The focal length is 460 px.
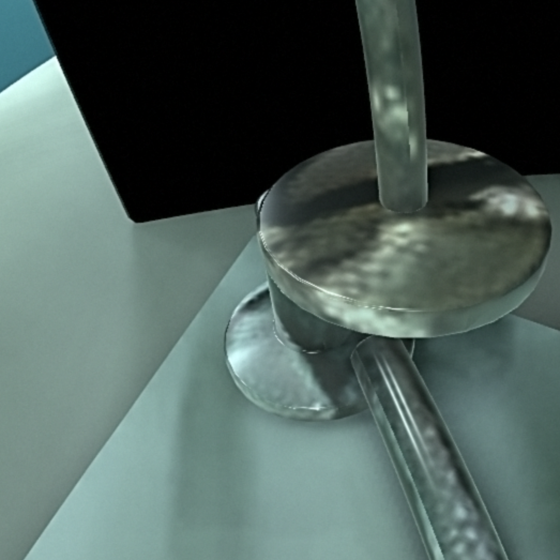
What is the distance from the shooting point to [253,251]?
104 mm

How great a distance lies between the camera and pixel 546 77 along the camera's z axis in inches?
3.72

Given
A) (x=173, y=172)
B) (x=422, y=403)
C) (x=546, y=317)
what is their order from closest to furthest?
(x=422, y=403) < (x=546, y=317) < (x=173, y=172)

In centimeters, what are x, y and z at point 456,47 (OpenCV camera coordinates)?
(4.2, -5.4, 9.2)

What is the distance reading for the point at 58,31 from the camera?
0.09 metres

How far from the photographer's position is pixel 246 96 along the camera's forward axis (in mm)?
102

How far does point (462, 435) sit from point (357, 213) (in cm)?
3.8

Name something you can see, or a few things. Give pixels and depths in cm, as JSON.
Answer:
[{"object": "shiny metal disc", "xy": [403, 251], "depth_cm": 4.5}]

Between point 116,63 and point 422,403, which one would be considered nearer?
point 422,403

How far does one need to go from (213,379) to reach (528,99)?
100 millimetres

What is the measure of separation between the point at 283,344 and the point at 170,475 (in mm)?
28

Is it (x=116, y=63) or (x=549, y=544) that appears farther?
(x=116, y=63)

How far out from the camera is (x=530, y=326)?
76 millimetres

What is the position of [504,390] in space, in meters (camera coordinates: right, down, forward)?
(0.037, 0.017, 0.067)

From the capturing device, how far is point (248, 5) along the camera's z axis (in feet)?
0.29

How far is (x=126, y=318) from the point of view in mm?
99

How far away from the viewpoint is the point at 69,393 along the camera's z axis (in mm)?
85
